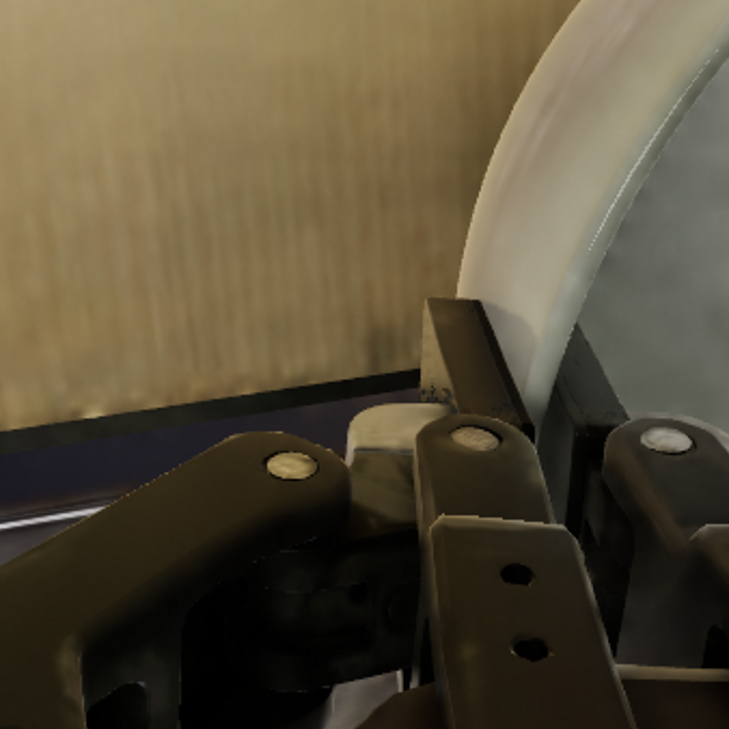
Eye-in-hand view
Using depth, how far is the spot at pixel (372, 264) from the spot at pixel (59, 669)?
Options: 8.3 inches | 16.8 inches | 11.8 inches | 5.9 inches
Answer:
5.9 inches
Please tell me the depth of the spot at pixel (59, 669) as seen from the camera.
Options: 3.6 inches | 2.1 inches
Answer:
3.6 inches
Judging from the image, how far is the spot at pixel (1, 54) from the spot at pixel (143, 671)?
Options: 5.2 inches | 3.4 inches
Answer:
5.2 inches
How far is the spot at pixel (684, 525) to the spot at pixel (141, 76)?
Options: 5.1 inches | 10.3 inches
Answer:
5.1 inches
